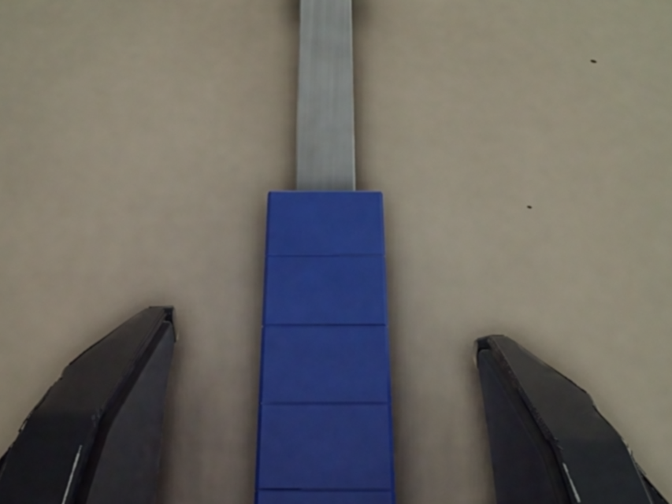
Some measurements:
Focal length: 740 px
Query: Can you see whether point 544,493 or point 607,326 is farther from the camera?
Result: point 607,326
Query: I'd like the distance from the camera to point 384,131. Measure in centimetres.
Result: 12.7 cm
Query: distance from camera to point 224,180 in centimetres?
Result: 12.2 cm
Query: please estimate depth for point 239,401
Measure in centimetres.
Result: 10.5 cm
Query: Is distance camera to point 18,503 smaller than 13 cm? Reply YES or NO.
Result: YES
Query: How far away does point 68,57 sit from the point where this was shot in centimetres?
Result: 13.4 cm
